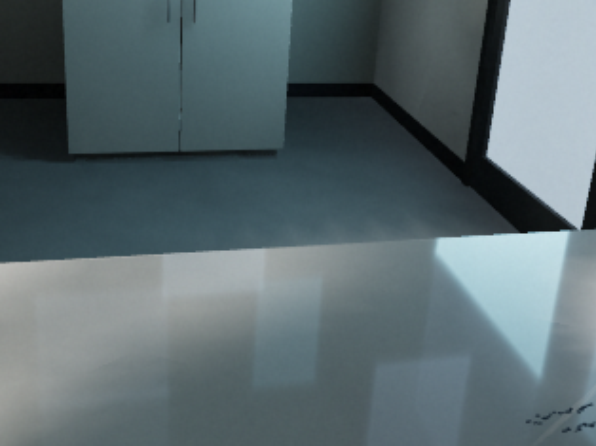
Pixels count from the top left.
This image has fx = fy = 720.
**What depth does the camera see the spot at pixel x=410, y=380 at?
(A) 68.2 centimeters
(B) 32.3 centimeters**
(A)

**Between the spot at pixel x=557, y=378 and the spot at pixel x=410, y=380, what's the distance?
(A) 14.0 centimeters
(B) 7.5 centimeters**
(A)

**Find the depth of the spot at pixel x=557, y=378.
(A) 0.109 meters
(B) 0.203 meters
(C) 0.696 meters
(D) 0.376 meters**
(C)

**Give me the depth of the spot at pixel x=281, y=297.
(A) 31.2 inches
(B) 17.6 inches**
(A)

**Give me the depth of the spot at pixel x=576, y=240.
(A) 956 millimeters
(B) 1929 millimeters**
(A)

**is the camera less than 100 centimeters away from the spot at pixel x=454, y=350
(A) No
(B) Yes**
(B)

